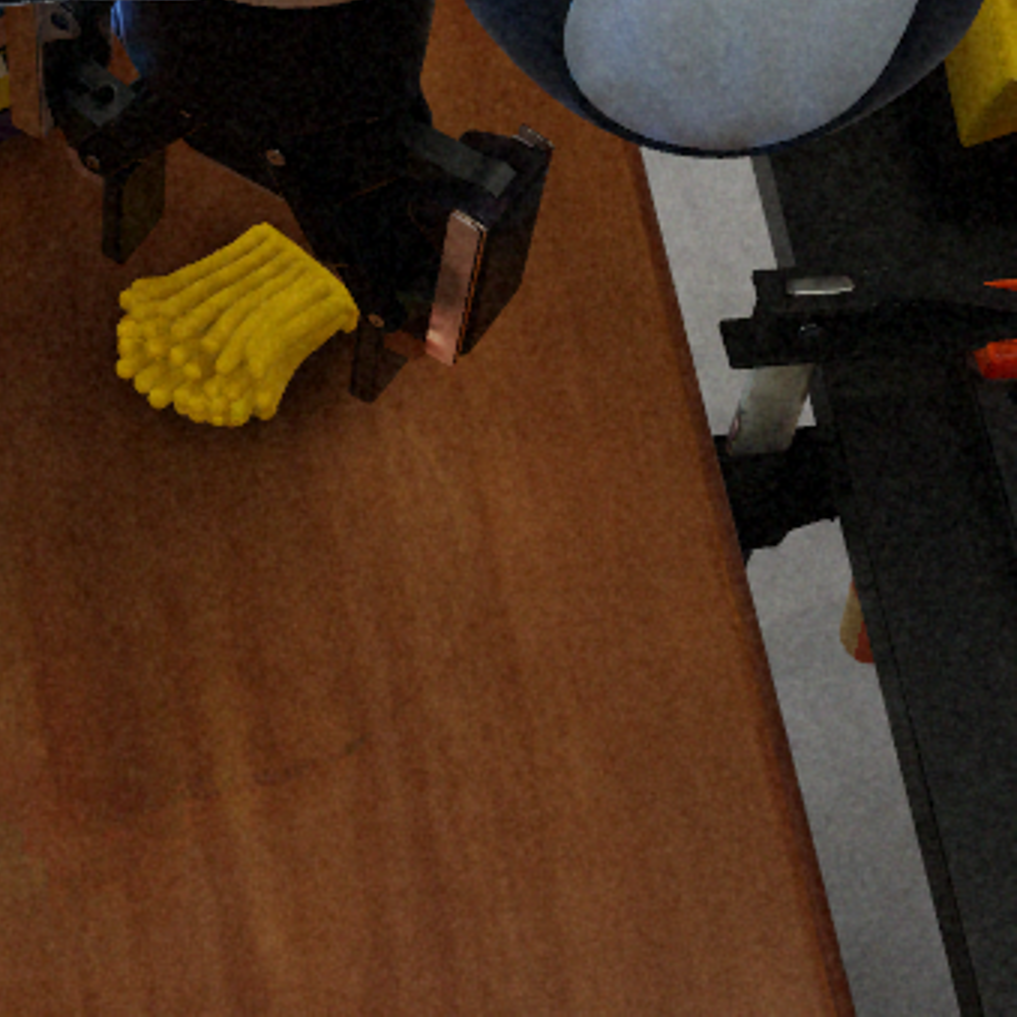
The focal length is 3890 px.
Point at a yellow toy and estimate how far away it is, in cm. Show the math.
Pixel: (220, 325)
Endpoints: (171, 273), (287, 382)
Apparent span = √((287 - 171)² + (382 - 273)²) = 159 px
True span ≈ 4.3 cm
Depth = focal length × true span / apparent span = 3890 × 4.3 / 159 = 105.2 cm
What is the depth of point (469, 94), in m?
1.108
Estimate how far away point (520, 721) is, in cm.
99.5
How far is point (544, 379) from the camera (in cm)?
105.5
